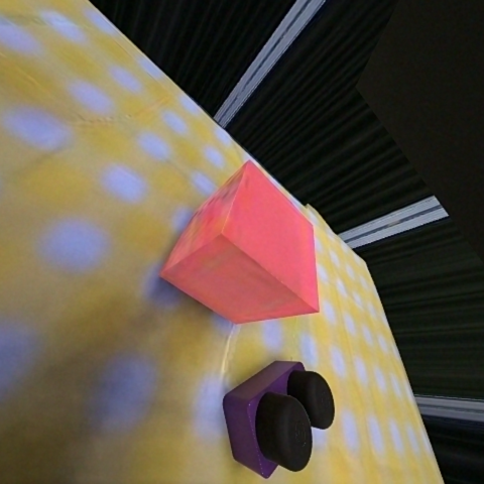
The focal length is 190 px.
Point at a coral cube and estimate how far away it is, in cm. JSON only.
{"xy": [235, 259], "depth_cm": 8.6}
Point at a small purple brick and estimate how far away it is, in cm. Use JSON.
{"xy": [299, 395], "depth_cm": 11.3}
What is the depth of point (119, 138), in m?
0.146
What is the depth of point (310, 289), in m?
0.102
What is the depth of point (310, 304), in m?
0.096
